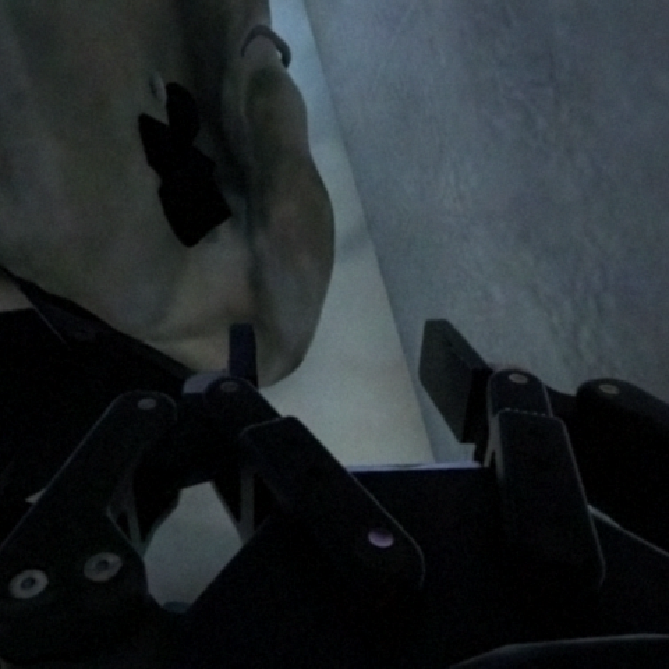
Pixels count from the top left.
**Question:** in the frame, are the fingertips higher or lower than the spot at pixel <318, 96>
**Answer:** lower

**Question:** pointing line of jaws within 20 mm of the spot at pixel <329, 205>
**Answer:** no

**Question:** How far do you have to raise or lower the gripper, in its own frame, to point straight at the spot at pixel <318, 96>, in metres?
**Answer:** up: 0.071 m

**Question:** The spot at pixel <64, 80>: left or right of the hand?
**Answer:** left

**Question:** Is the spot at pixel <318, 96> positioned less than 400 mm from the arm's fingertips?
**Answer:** yes

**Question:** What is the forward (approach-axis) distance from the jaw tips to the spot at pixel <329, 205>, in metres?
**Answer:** 0.041 m

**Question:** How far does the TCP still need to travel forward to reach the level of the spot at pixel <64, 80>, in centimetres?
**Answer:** 6.1 cm

